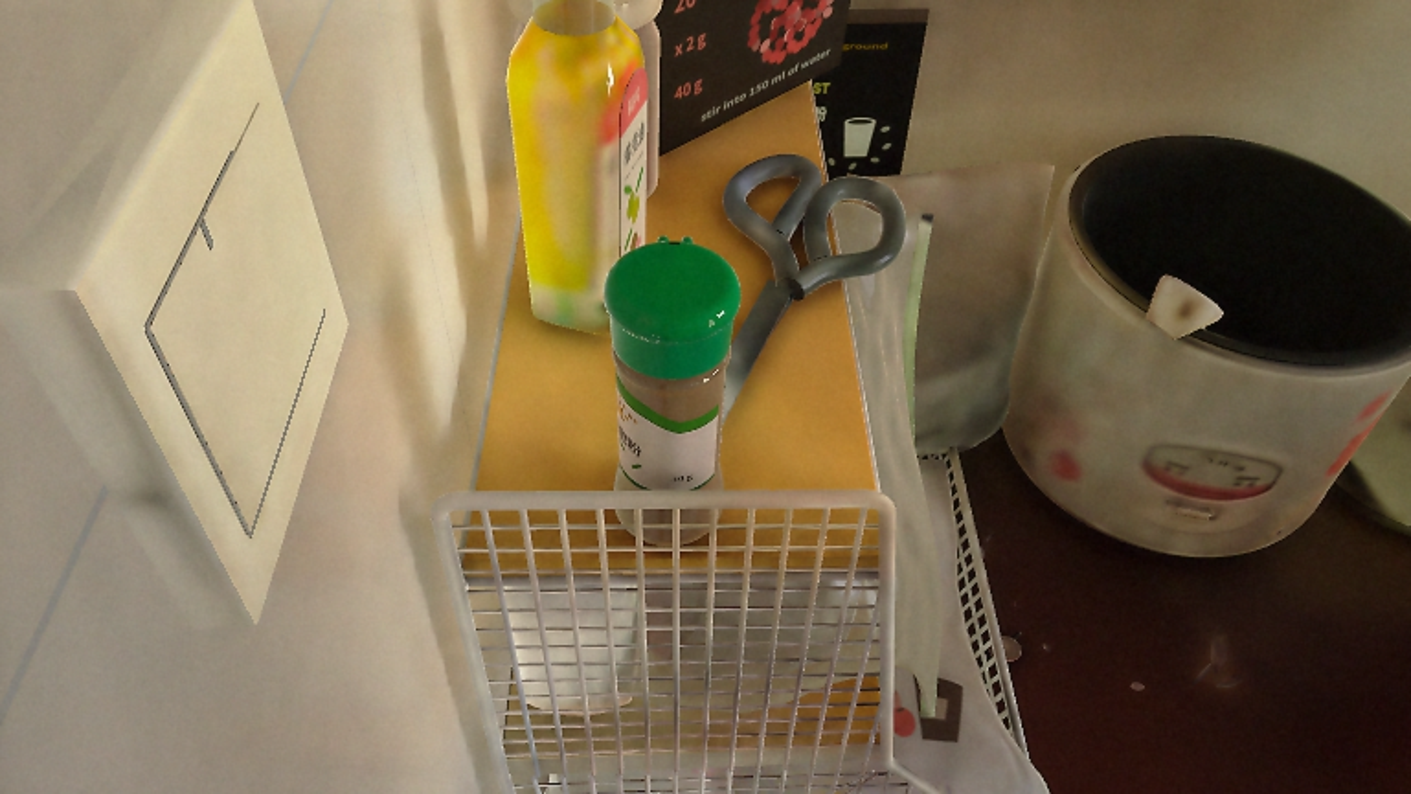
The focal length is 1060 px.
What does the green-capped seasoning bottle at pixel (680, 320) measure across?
39 millimeters.
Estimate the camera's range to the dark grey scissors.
503 millimeters.
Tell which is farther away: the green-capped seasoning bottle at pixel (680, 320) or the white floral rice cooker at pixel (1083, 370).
The white floral rice cooker.
